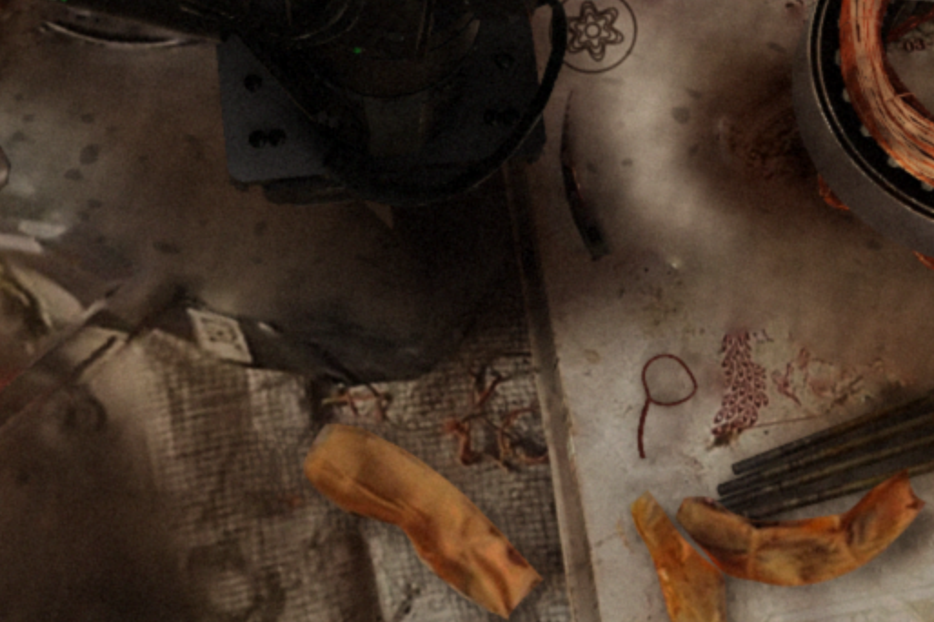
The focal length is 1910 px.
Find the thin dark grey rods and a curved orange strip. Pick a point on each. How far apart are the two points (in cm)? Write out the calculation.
Thin dark grey rods: at (918, 444), depth ≈ 67.4 cm
Curved orange strip: at (449, 530), depth ≈ 66.8 cm
Gap across the image ≈ 16.8 cm
Depth gap = 67.4 - 66.8 = 0.6 cm
Straight-line distance = √(gap across the image² + depth gap²) = √(16.8² + 0.6²) = 16.8 cm
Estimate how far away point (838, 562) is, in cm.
65.8
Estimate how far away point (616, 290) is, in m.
0.694
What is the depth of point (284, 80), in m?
0.552
